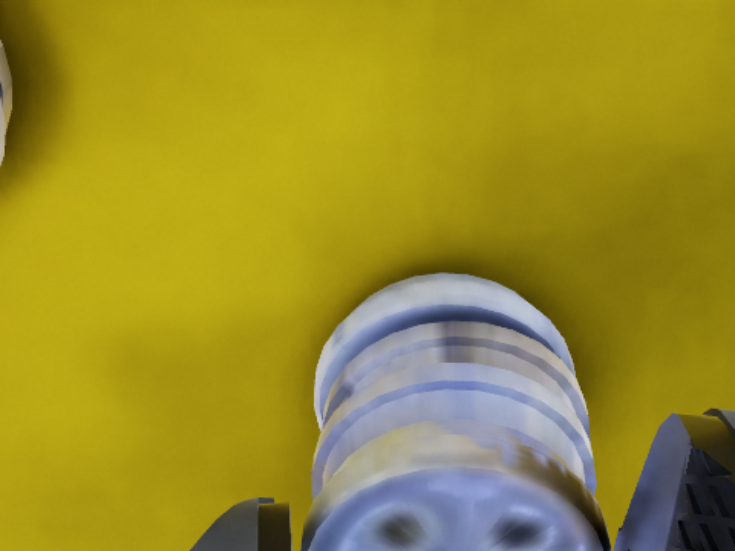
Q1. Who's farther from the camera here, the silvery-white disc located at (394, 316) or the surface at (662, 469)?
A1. The silvery-white disc located at (394, 316).

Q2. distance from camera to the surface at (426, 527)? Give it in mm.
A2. Approx. 82 mm.

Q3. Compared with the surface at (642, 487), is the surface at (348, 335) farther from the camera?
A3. Yep.

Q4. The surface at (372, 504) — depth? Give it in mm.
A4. Approx. 81 mm.

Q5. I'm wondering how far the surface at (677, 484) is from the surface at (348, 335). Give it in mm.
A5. Approx. 42 mm.

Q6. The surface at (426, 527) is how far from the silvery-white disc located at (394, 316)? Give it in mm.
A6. Approx. 21 mm.

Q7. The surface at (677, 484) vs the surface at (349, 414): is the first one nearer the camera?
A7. Yep.

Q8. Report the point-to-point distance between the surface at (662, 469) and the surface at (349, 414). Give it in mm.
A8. Approx. 31 mm.

